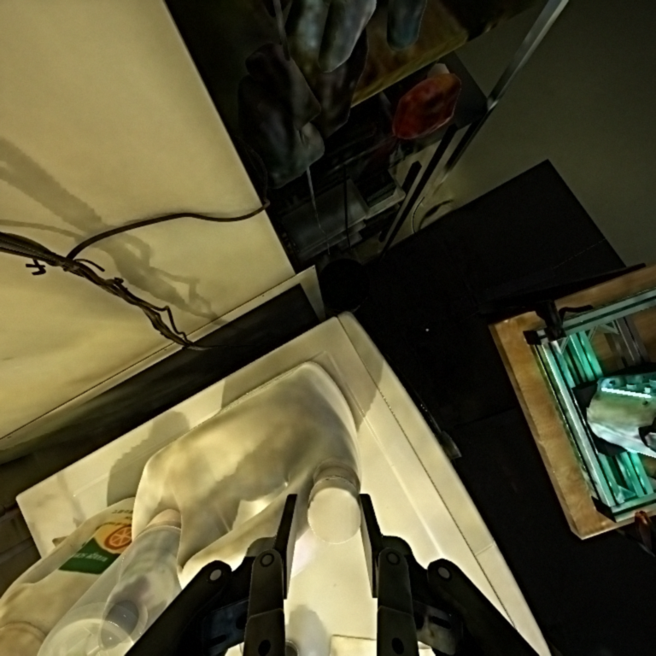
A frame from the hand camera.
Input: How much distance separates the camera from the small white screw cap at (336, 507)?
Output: About 13cm
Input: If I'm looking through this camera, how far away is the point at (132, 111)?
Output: About 11cm
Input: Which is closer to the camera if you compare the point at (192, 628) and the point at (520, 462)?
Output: The point at (192, 628)
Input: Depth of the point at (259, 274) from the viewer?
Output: About 35cm
